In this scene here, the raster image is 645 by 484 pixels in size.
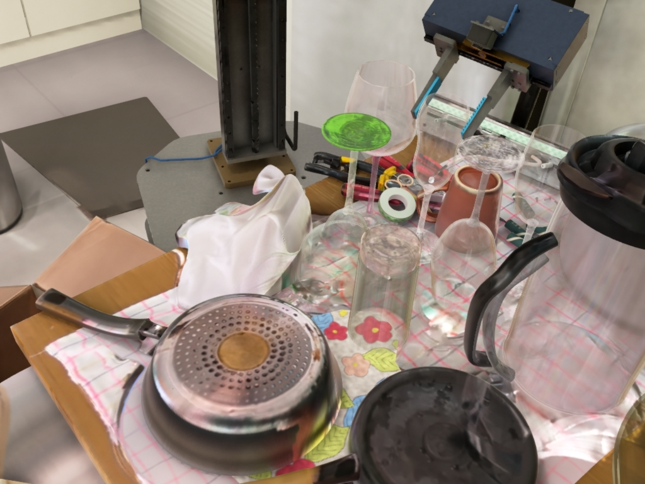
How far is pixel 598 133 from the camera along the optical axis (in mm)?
1470

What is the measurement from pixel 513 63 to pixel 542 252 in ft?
0.724

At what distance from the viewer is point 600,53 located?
1390 mm

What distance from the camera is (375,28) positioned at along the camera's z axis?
171.4cm

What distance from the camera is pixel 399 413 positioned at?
639 millimetres

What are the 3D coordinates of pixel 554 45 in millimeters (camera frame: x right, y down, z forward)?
(240, -203, 688)

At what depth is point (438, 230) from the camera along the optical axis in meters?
0.869

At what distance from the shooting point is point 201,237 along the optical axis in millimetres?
832

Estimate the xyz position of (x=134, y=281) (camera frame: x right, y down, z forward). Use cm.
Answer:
(-22.6, 4.7, 79.8)

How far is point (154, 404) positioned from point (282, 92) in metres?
0.933

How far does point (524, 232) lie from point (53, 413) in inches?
24.28

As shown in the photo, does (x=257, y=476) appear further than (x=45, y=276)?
No

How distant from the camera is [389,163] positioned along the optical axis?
97.7 centimetres

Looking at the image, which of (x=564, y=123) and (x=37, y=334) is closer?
(x=37, y=334)

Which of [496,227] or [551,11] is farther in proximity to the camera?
[496,227]

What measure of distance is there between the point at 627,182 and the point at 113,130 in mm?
2114

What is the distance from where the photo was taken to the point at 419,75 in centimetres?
166.3
